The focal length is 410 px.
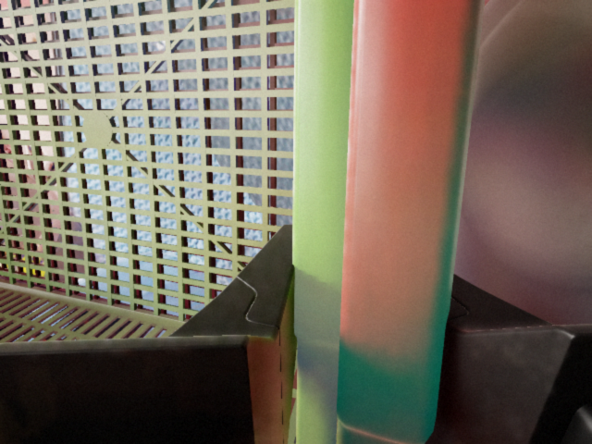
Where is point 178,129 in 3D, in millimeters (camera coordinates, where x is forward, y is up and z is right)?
(183, 41, -53)

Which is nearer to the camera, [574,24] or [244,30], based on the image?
[244,30]

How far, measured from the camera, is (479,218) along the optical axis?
1.517ft

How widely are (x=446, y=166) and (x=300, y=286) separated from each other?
4.1 cm

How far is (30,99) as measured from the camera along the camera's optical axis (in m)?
0.212

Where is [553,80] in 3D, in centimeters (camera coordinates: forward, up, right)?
(41.6, 14.4, 26.3)

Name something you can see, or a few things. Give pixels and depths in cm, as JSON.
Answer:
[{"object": "green plastic basket", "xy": [325, 91], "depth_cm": 7.1}, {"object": "red plastic basket", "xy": [376, 405], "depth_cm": 6.2}]

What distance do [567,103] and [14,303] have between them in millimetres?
504

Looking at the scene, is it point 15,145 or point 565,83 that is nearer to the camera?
point 15,145

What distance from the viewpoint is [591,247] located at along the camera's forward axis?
438 mm

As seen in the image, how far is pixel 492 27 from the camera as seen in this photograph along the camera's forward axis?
0.808 feet

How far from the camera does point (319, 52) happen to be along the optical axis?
0.228ft

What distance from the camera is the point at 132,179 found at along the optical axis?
0.199 meters

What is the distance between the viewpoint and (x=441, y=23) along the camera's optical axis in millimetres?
48

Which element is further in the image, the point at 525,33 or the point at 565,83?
the point at 565,83

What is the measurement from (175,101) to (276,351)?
15.2cm

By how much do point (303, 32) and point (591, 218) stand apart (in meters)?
0.479

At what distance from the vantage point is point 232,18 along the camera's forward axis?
0.529ft
